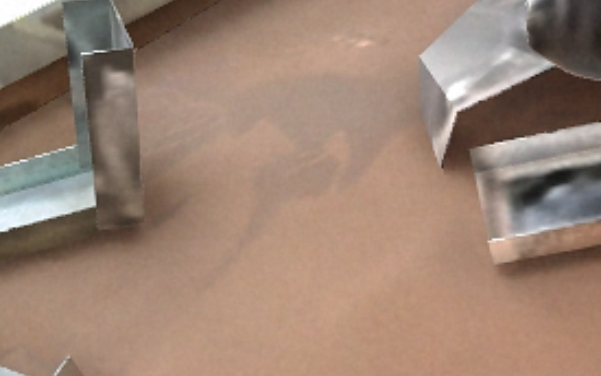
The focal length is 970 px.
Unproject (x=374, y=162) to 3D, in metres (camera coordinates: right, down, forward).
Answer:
(0.022, -0.007, 0.283)

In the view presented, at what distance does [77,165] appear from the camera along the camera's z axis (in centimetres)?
31.7

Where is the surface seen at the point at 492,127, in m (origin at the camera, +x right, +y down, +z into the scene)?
(0.055, -0.017, 0.280)

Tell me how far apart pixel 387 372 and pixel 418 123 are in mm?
89

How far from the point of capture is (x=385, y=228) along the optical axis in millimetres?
263

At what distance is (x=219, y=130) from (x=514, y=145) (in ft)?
0.331

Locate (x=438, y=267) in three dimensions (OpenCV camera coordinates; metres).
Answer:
(0.035, 0.020, 0.248)

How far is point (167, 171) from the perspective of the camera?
30.7cm

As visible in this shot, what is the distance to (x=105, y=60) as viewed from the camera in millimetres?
254

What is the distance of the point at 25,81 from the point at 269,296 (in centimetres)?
14.5

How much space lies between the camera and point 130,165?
27.5cm

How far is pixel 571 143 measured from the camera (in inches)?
10.22

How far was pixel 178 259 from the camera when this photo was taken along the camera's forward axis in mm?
277

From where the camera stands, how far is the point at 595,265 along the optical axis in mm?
235

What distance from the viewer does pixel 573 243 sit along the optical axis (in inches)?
9.32
